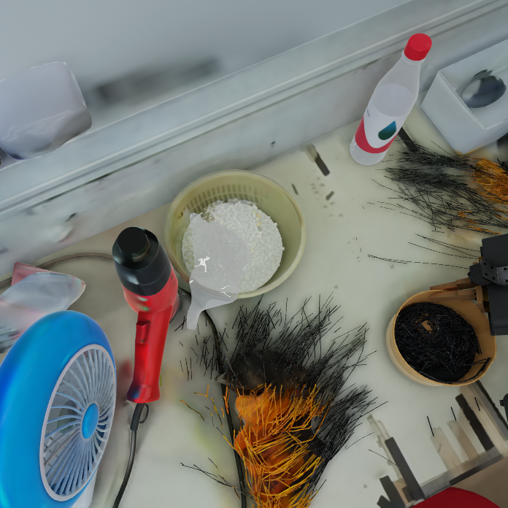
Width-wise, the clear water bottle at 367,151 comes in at 61 mm.
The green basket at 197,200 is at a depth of 704 mm.
